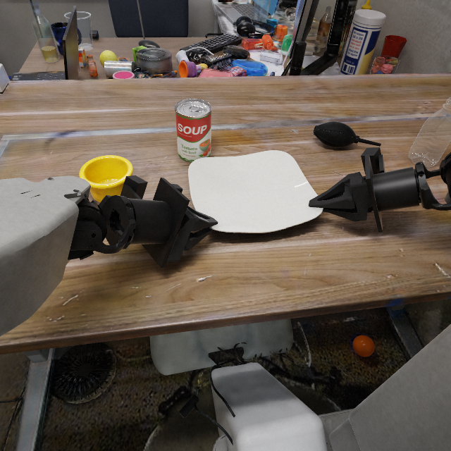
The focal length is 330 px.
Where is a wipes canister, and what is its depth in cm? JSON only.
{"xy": [361, 51], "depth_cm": 123.9}
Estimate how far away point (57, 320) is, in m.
0.42
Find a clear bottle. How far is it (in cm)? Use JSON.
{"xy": [45, 40], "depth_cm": 123.9}
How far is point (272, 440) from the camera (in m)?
0.70
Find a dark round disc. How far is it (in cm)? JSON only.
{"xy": [96, 369], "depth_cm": 119.7}
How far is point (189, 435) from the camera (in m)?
1.09
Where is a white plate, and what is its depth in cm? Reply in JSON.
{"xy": [225, 184], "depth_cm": 60.7}
